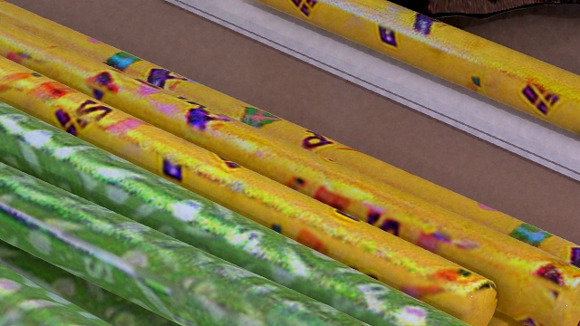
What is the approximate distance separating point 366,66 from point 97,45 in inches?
6.20

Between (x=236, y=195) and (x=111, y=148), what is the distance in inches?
2.99

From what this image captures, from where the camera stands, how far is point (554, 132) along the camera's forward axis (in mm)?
839

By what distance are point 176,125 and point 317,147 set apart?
7.2 cm

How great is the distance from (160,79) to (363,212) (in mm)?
186

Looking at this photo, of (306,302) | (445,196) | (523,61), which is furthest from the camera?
(523,61)

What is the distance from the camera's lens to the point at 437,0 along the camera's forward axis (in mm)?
930

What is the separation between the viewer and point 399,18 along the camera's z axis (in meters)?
0.902

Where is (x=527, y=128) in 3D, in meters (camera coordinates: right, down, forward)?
(0.129, -0.019, 0.843)

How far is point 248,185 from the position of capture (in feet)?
2.267

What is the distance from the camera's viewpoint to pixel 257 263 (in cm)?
64.6

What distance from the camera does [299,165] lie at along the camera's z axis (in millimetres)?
707

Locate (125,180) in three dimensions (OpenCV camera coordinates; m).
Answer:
(-0.073, 0.008, 0.694)

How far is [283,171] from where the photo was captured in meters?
0.709

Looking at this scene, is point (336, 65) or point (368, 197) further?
point (336, 65)

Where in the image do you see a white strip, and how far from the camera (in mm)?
[546, 155], 813 mm

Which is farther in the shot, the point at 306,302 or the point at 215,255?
the point at 215,255

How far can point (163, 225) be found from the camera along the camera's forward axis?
675 millimetres
